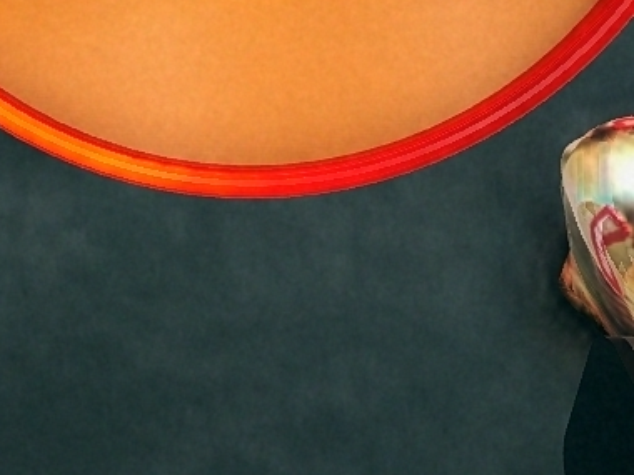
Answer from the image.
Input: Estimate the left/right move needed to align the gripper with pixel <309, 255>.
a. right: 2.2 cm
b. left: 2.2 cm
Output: a
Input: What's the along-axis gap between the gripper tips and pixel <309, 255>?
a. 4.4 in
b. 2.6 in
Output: a
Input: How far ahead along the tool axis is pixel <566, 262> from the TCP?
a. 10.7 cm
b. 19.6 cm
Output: a
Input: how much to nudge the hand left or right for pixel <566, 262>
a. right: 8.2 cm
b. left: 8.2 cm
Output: a
